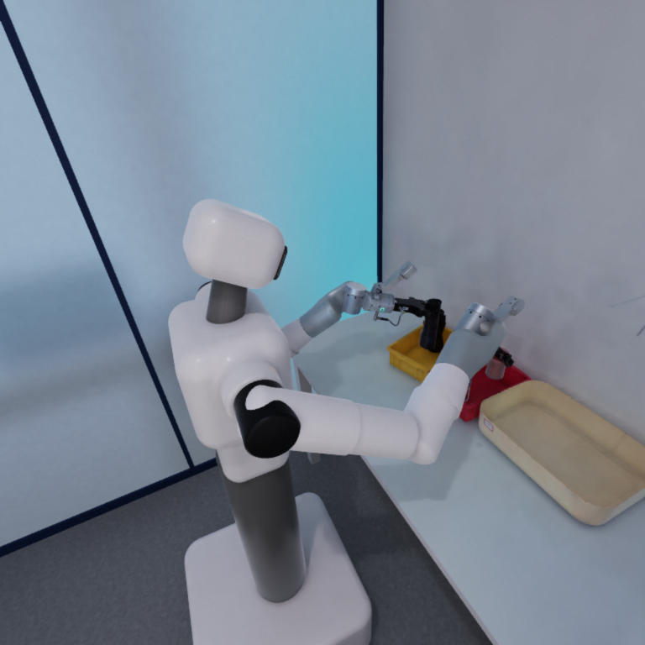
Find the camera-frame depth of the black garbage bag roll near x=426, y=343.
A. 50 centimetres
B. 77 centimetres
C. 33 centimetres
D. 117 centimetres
D.
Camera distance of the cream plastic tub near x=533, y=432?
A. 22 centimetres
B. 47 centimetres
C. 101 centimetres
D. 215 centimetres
C.
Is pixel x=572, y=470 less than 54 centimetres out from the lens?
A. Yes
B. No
B.
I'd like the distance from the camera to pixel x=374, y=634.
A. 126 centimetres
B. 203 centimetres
A.
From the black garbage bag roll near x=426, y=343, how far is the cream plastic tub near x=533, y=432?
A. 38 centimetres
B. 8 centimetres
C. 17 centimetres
A.
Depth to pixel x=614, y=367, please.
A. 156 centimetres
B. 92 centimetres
B.
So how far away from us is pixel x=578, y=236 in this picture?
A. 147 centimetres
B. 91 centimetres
B.
